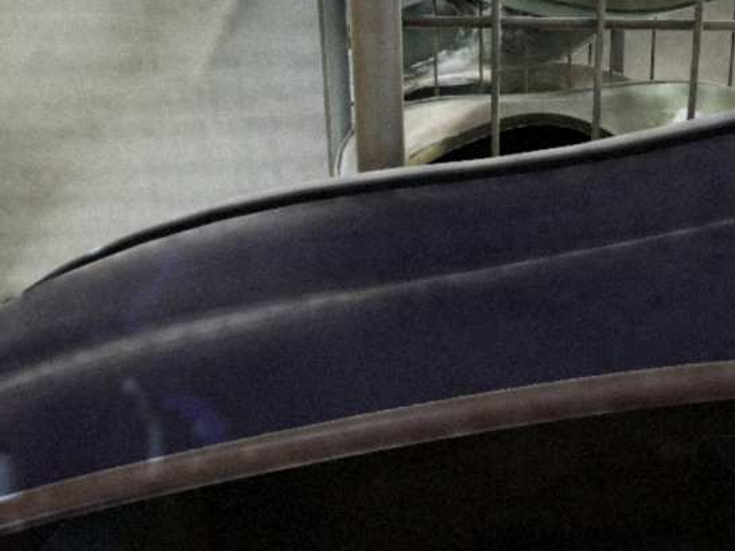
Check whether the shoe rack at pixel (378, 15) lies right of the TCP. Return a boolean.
false
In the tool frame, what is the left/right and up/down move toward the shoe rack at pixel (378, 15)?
left by 1.4 cm, then up by 7.4 cm
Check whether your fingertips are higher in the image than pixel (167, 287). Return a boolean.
false
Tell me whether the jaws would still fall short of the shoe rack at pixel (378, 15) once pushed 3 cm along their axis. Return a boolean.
true
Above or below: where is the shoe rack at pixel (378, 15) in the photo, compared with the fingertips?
above
